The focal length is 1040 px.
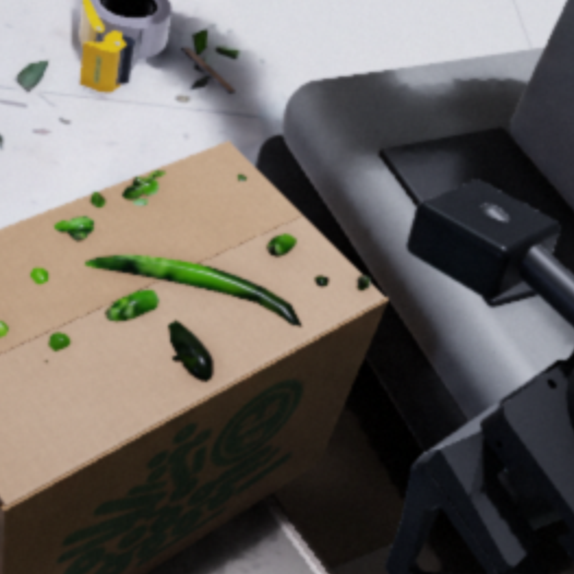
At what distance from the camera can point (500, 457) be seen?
35.6 cm

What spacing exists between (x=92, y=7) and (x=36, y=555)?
2.715ft

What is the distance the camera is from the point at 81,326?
63.6cm

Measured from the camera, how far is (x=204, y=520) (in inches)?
30.30

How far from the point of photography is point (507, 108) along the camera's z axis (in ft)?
3.546

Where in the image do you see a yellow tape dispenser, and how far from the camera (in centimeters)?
(127, 20), 126.9 centimeters

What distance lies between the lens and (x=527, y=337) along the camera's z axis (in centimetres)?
87.1

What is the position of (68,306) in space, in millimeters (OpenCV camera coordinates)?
(-135, 12, 644)

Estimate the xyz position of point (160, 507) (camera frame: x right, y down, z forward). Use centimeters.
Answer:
(-8.4, 14.6, 69.4)

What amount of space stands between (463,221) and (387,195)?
58.4 cm

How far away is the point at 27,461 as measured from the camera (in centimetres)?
56.9

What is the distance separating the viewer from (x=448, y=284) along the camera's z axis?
35.44 inches

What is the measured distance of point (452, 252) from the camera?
0.381m

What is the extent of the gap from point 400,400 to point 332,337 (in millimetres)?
293
